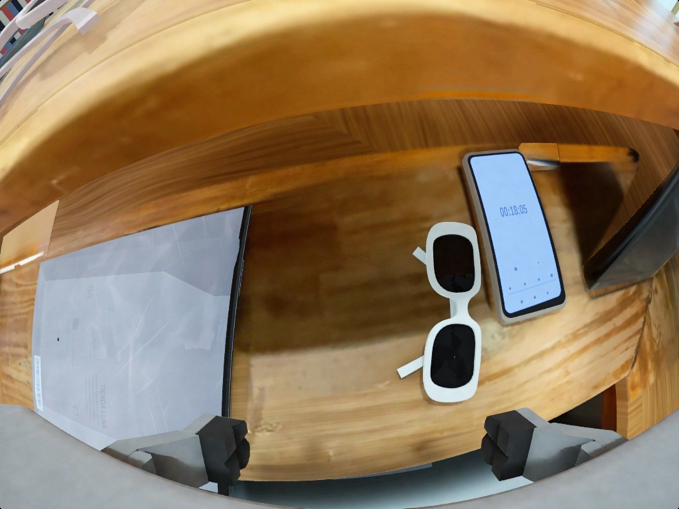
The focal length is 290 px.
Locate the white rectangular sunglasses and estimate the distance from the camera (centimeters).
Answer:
(459, 255), 24.0 centimeters

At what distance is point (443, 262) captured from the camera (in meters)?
0.241

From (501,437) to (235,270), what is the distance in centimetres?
26.0

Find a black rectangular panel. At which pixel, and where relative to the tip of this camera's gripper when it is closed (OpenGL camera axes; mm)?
(654,243), offset (329, 72, -102)

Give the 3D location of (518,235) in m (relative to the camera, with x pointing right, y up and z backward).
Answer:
(0.184, 0.019, -0.261)

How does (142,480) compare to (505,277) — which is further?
(505,277)

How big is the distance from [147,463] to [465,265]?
24.8cm

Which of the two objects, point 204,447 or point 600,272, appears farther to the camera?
point 600,272

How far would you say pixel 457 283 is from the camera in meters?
0.233

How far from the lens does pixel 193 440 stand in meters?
0.063

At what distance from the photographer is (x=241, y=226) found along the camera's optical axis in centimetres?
28.7

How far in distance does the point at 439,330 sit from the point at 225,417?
0.615 feet

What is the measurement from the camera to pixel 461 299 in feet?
0.743

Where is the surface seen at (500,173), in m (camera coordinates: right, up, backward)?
(0.179, 0.089, -0.282)

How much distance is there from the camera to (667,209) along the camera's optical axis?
142 millimetres

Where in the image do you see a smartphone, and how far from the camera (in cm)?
[501,184], 27.8 cm

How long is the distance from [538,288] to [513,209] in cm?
8.7

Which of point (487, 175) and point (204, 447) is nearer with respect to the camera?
point (204, 447)

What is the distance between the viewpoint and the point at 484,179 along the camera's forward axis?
0.921ft

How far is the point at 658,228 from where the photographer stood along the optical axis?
6.43 inches
